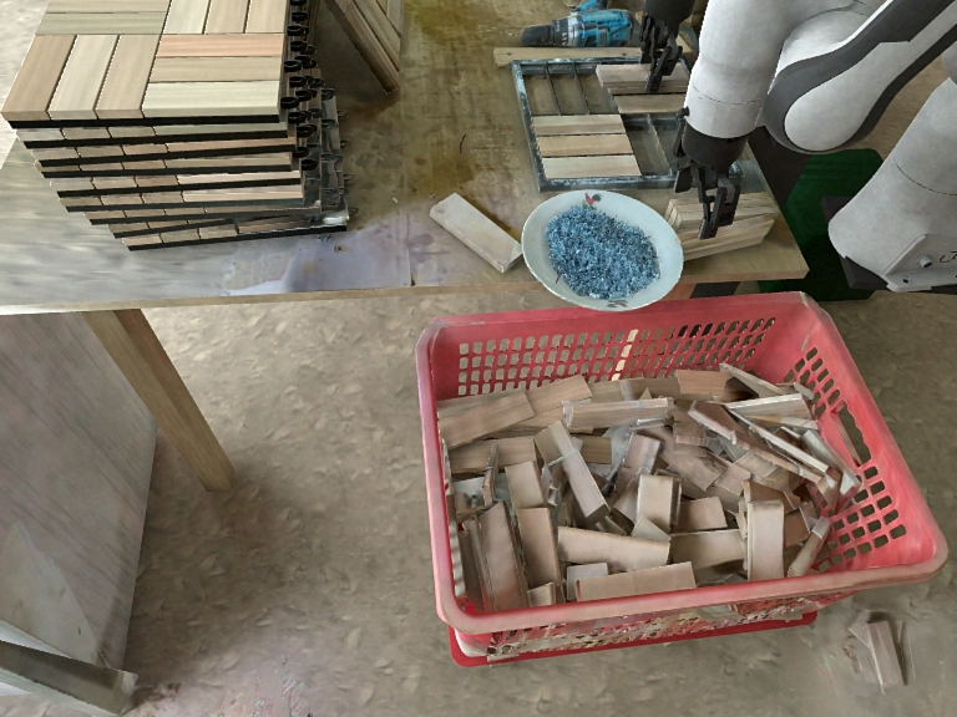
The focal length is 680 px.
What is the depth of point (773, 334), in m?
1.06
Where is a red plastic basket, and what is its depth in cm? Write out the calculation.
Pixel: (920, 554)
Endpoints: (427, 494), (900, 454)
Size in pixels = √((900 − 427)² + (494 − 454)²) = 475 px
True size ≈ 60.8 cm
Depth = focal length × true size ÷ size in pixels = 680 × 60.8 ÷ 475 = 87.0 cm
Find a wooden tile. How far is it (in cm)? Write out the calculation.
Pixel: (185, 168)
Endpoints: (42, 173), (292, 158)
Size in pixels = √((292 − 42)² + (173 − 158)²) = 250 px
True size ≈ 29.2 cm
Depth = focal length × true size ÷ size in pixels = 680 × 29.2 ÷ 250 = 79.4 cm
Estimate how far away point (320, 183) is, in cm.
88.7
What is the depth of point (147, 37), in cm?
81.3
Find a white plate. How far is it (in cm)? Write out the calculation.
Pixel: (588, 197)
Endpoints: (522, 250), (682, 250)
Size in pixels = 682 − 522 = 160 px
True size ≈ 21.7 cm
Depth = focal length × true size ÷ size in pixels = 680 × 21.7 ÷ 160 = 92.2 cm
